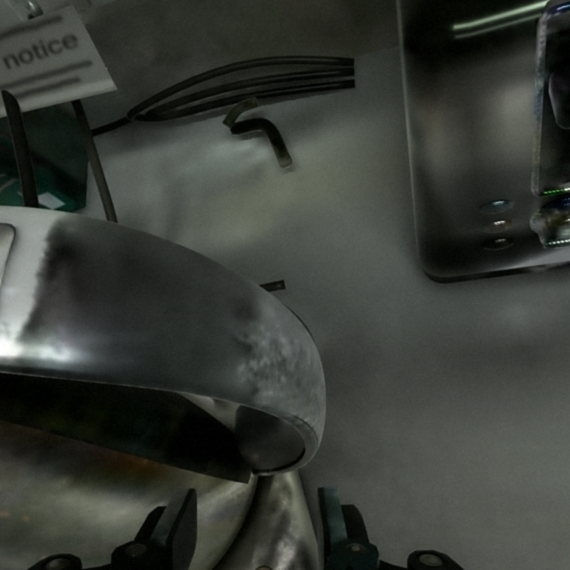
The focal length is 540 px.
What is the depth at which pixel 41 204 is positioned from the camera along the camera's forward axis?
0.47 meters

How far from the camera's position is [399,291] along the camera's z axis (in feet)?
1.10

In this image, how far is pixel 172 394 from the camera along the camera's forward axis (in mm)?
232

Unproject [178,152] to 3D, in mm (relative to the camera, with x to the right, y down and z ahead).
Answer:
(-91, -113, 466)

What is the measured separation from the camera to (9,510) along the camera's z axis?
16.7 centimetres

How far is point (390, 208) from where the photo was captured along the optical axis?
1.194ft

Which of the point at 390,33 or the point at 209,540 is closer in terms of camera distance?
the point at 209,540

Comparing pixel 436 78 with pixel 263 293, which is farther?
pixel 436 78

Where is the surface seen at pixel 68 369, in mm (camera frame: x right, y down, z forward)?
(-46, 18, 117)

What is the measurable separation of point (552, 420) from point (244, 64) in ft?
1.10

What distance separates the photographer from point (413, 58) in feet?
0.62

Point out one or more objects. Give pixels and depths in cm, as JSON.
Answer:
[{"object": "black cable", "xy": [22, 156], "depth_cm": 32.6}]

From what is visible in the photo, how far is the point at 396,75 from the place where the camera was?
41.5 cm

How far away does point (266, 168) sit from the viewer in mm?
421

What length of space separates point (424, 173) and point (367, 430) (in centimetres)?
14.8

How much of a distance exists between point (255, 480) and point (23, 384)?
5.97 inches

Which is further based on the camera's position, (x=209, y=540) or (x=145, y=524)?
(x=209, y=540)
